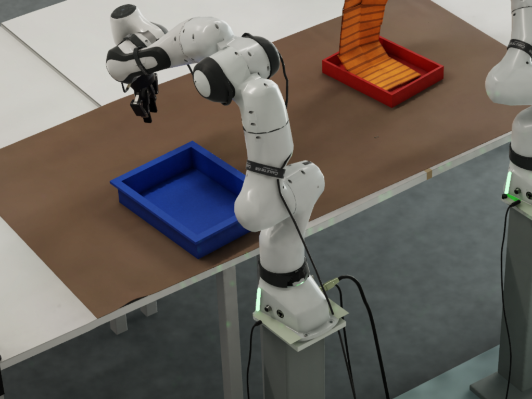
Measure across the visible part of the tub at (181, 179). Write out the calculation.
Physical size ≈ 28.5 cm
Edge pixels: (148, 223), (244, 174)
Size in pixels = sqrt((244 - 148)^2 + (223 - 174)^2) = 108 px
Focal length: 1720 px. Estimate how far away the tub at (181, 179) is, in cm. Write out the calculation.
Depth = focal length * physical size / size in pixels = 1720 * 28.5 / 108 = 453.9 cm
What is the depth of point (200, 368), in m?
5.141
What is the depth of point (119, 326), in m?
5.276
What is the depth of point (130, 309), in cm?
422.9
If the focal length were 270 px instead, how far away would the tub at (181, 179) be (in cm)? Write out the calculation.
Depth = focal length * physical size / size in pixels = 270 * 28.5 / 108 = 71.2 cm
